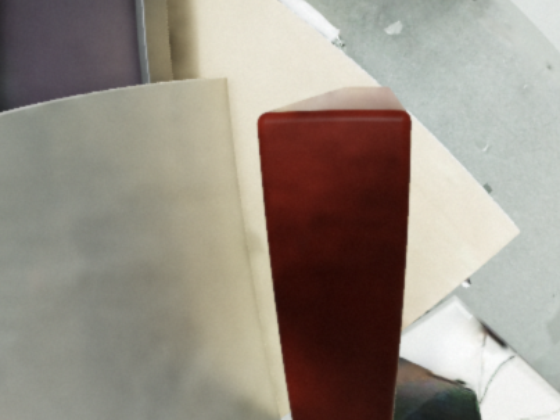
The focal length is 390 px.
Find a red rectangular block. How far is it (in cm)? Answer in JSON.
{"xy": [351, 259], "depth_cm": 10.9}
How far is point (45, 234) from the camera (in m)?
0.13
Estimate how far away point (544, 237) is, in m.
1.25
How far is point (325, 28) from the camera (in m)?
0.36
